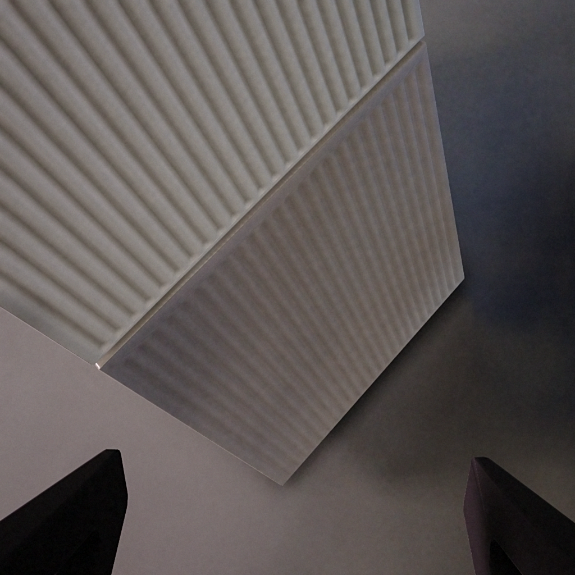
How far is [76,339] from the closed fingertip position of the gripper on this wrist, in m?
0.073

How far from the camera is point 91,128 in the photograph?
120mm

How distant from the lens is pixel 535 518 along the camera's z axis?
79 millimetres

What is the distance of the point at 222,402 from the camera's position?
0.668 feet

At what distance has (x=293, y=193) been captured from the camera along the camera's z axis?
0.173 metres

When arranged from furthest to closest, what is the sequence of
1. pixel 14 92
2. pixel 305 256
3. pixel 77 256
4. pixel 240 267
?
1. pixel 305 256
2. pixel 240 267
3. pixel 77 256
4. pixel 14 92

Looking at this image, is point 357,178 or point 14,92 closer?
point 14,92

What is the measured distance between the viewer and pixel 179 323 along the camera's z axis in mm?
169

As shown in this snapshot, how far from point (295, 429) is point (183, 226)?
0.450 ft

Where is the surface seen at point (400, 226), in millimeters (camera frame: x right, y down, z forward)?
(47, -26, 226)

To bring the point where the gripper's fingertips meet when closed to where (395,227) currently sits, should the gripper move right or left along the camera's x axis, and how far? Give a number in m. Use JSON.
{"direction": "right", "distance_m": 0.044}

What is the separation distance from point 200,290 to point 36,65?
7.9cm

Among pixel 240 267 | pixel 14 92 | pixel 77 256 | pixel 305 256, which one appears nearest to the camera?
pixel 14 92

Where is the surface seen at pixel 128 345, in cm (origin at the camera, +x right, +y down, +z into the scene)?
(-4.7, 1.7, 15.8)

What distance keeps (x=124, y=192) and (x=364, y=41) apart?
0.087m

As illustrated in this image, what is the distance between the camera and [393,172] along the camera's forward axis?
20.5cm

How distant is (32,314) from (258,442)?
130mm

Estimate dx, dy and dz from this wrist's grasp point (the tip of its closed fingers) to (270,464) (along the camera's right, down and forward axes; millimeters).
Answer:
(-9, 46, 148)

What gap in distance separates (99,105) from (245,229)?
59mm

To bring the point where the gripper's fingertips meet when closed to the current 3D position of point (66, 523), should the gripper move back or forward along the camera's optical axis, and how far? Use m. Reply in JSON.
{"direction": "back", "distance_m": 0.025}

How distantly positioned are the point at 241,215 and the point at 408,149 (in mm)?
80

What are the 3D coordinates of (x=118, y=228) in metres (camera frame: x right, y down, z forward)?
(-0.043, -0.015, 0.137)

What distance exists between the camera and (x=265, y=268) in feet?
0.602

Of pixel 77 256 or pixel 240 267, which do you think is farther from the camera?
pixel 240 267

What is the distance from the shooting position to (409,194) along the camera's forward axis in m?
0.220

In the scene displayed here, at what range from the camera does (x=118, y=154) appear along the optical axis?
12.7cm

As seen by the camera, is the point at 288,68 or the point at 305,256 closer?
the point at 288,68
